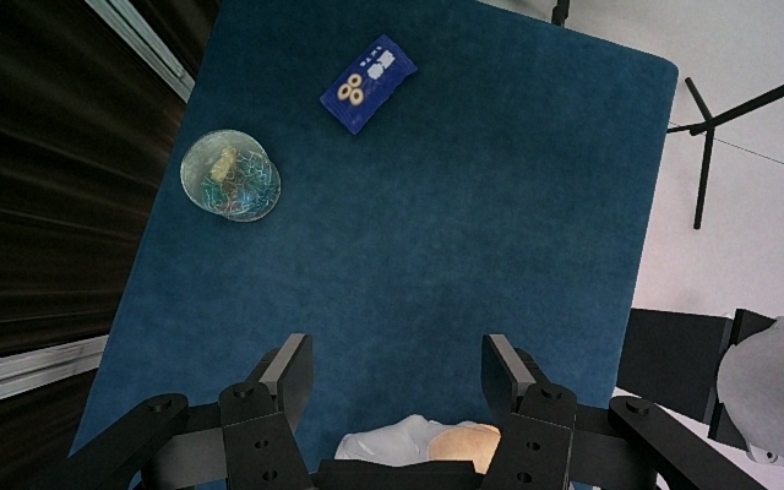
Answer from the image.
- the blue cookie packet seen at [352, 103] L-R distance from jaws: left 0.06 m
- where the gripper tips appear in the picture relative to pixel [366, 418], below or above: above
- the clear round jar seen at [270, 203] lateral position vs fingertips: left 0.15 m
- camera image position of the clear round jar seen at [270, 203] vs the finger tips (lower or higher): higher
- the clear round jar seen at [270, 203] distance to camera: 0.47 m
